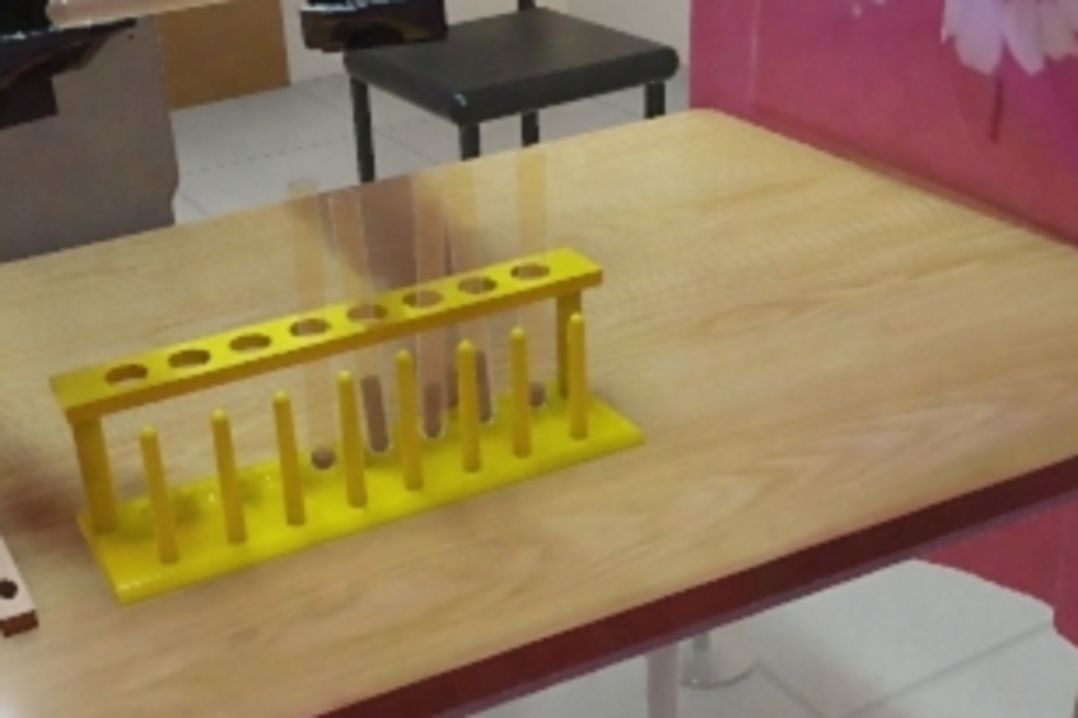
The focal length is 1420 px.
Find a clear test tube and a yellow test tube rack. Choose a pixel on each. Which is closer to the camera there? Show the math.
Clear test tube: at (117, 5), depth ≈ 57.4 cm
Yellow test tube rack: at (190, 541), depth ≈ 70.9 cm
Comparison: 57.4 < 70.9
Closer: clear test tube
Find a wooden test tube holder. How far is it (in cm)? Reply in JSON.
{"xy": [1, 583], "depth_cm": 68.5}
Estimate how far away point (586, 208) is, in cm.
109.9
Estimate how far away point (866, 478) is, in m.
0.730
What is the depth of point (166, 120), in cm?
112.9
